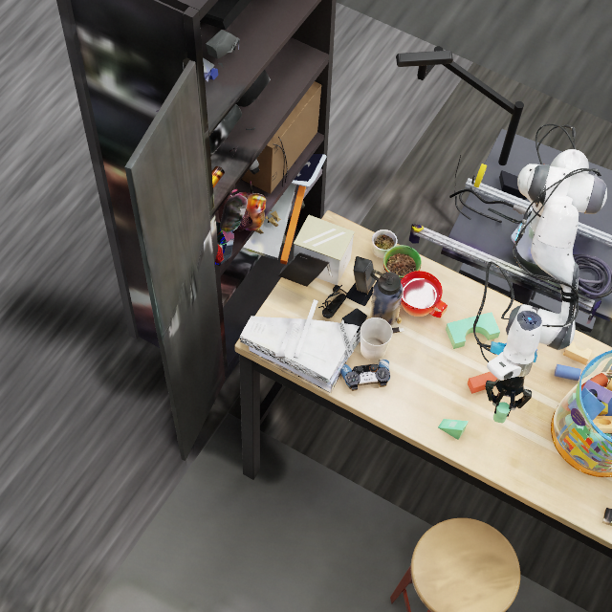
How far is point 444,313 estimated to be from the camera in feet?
12.433

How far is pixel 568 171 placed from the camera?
3314mm

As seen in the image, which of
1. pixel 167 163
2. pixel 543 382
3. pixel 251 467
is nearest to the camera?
pixel 167 163

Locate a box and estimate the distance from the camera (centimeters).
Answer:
(317,233), 378.1 centimeters

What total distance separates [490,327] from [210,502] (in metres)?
1.422

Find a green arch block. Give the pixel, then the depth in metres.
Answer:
(459,329), 3.758 metres

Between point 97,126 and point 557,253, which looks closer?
point 557,253

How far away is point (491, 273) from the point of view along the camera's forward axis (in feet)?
13.111

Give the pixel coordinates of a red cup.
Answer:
(426, 299)

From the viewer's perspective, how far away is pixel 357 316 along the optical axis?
3768mm

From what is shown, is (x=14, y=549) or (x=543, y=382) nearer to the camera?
(x=543, y=382)

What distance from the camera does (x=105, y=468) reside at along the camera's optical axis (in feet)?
15.264

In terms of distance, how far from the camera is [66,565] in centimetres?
444.6

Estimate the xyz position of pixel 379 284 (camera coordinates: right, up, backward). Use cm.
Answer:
(22.1, 6.5, -363.7)

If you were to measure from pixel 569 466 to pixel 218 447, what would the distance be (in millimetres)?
1596

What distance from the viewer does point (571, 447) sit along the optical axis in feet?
11.533

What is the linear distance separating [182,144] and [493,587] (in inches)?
65.68

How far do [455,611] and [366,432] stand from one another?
1.160 metres

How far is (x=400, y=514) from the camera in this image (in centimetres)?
457.8

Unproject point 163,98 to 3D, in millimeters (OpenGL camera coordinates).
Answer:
(-412, 596, -3470)
